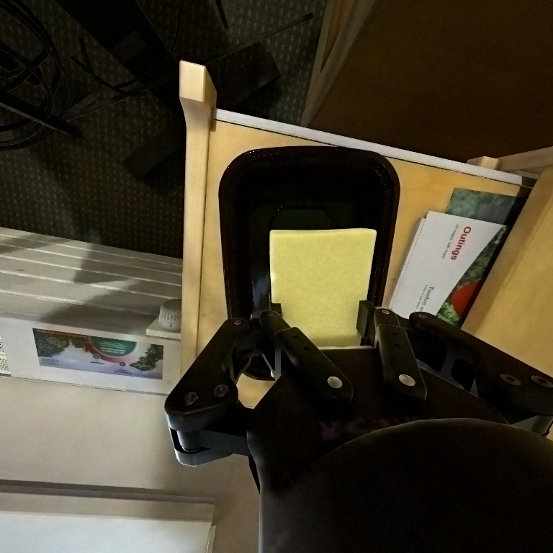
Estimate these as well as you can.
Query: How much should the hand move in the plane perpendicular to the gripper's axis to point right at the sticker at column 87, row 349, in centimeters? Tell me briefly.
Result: The move is 34.2cm left and 15.9cm down.
